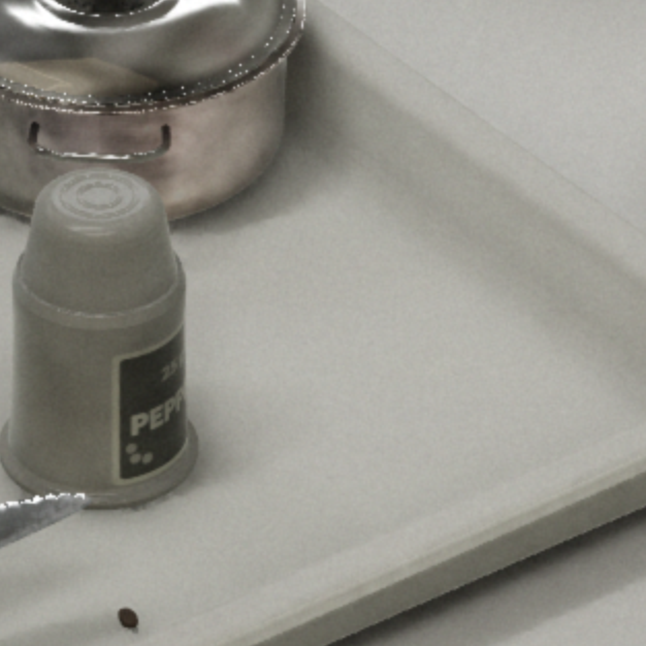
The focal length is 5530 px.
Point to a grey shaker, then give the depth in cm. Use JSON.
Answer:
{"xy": [79, 265], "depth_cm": 122.6}

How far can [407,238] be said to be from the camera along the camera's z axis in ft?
4.434

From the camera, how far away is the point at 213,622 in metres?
1.182

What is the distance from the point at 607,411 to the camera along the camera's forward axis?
4.245ft

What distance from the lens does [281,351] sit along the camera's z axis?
1310 millimetres

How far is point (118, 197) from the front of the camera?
4.047 feet

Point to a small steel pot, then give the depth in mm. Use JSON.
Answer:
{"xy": [36, 151], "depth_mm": 1316}

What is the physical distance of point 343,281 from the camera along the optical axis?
4.381 ft

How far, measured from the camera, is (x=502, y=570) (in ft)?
4.105

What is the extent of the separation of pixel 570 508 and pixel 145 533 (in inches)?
3.79

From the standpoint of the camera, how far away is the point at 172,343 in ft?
4.084

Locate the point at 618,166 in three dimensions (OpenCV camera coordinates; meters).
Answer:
(0.074, -0.039, 1.390)

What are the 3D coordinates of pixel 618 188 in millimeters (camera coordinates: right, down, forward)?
(74, -33, 1382)

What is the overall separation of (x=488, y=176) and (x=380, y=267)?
34 millimetres

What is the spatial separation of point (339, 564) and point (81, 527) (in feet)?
0.256
